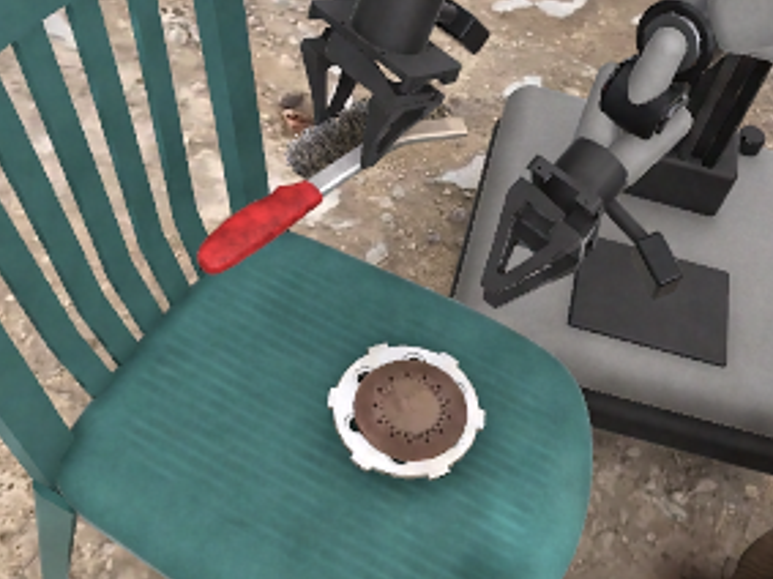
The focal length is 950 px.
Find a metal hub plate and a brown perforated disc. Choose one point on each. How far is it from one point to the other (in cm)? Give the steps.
Metal hub plate: at (381, 462), depth ~ 74.8 cm
Brown perforated disc: at (419, 421), depth ~ 77.4 cm
Gap across the image ~ 4.0 cm
Depth gap = 77.4 - 74.8 = 2.6 cm
Distance = sqrt(gap across the image**2 + depth gap**2) = sqrt(4.0**2 + 2.6**2) = 4.8 cm
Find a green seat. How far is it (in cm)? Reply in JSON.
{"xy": [244, 520], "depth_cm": 72.7}
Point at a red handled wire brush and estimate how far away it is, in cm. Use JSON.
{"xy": [331, 143], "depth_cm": 73.4}
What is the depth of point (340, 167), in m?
0.72
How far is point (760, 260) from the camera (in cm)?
126.3
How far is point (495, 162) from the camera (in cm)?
130.5
